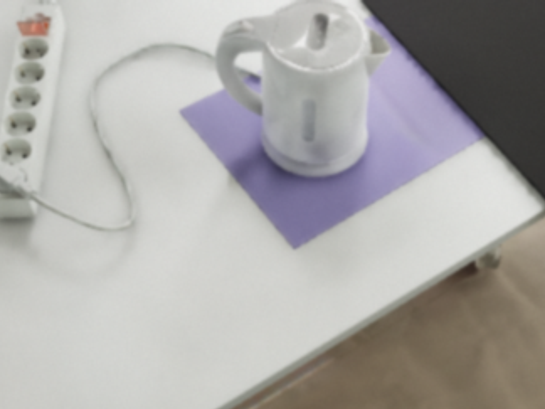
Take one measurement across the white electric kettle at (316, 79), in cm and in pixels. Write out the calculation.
True size ~ 19.0 cm
Edge pixels: (253, 16), (365, 128)
Size in the image = sqrt((365 - 253)**2 + (128 - 16)**2) = 158 px
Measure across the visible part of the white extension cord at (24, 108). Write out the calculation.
True size ~ 5.7 cm
Edge pixels: (3, 105), (51, 112)
Size in the image = sqrt((51 - 3)**2 + (112 - 105)**2) = 49 px
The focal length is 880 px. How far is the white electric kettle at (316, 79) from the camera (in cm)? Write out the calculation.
Depth = focal length * true size / size in the image = 880 * 19.0 / 158 = 105.8 cm
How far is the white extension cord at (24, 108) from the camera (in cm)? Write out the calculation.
Depth = focal length * true size / size in the image = 880 * 5.7 / 49 = 102.4 cm
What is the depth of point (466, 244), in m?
1.072
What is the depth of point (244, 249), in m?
1.046
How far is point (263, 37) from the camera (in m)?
0.989
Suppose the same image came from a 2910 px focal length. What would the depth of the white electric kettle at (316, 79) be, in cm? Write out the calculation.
Depth = focal length * true size / size in the image = 2910 * 19.0 / 158 = 349.9 cm
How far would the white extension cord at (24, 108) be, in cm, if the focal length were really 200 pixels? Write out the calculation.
Depth = focal length * true size / size in the image = 200 * 5.7 / 49 = 23.3 cm
